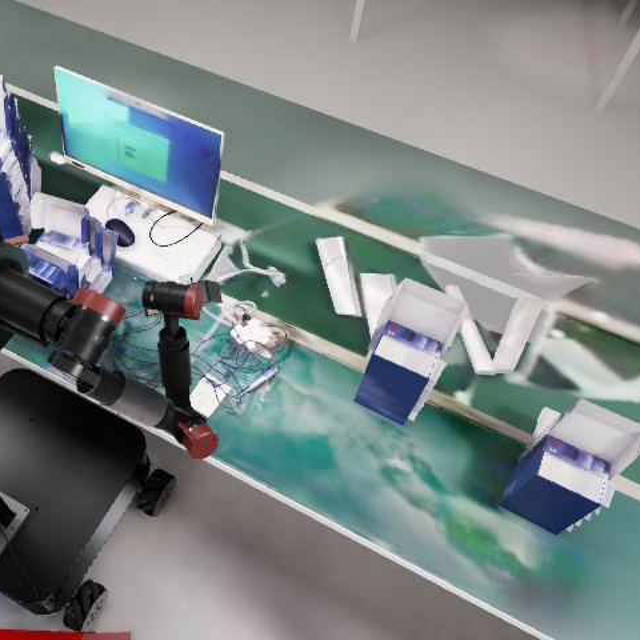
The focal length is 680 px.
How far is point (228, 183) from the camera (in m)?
2.123
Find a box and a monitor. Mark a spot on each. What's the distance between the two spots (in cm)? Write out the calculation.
Box: pixel (564, 464), depth ≈ 141.3 cm
Monitor: pixel (107, 131), depth ≈ 182.5 cm
Gap in the image plane ≈ 130.0 cm
Depth gap = 182.5 - 141.3 = 41.2 cm
Total distance = √(gap in the image plane² + depth gap²) = √(130.0² + 41.2²) = 136.4 cm
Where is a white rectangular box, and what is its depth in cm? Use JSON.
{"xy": [156, 267], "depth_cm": 186.7}
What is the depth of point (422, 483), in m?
1.601
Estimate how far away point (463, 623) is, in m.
2.109
